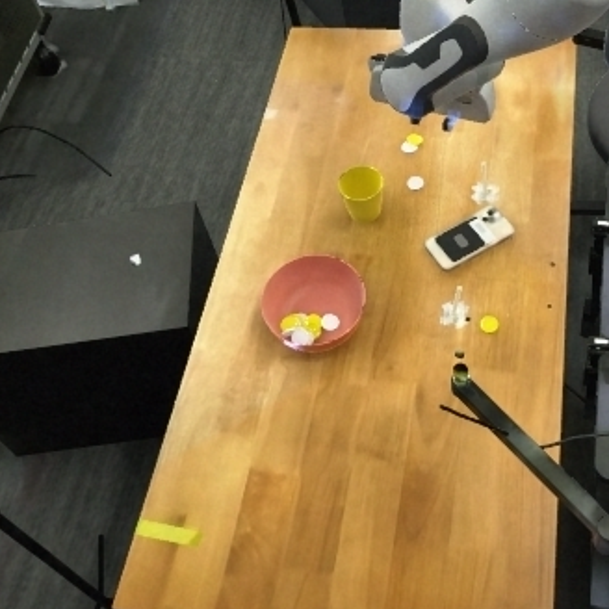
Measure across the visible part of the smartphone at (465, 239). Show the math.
True span ≈ 14.6 cm
Opposite edges: (432, 258), (505, 219)
Span in pixels = √((505 − 432)² + (258 − 219)²) = 83 px
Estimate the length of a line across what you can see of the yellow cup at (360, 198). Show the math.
True span ≈ 10.1 cm
Opposite edges: (360, 165), (360, 222)
Span in pixels = 222 − 165 = 57 px
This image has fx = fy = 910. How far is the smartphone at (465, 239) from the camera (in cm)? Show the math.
Distance from the camera = focal length × true span / span in pixels = 910 × 14.6 / 83 = 160.1 cm
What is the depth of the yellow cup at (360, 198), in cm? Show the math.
Distance from the camera = focal length × true span / span in pixels = 910 × 10.1 / 57 = 161.2 cm
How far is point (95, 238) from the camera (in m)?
2.006
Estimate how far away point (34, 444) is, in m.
2.213
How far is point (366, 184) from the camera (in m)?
1.617
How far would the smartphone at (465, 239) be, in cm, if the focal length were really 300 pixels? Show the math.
Distance from the camera = focal length × true span / span in pixels = 300 × 14.6 / 83 = 52.8 cm
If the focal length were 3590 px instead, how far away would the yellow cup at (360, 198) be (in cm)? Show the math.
Distance from the camera = focal length × true span / span in pixels = 3590 × 10.1 / 57 = 636.1 cm
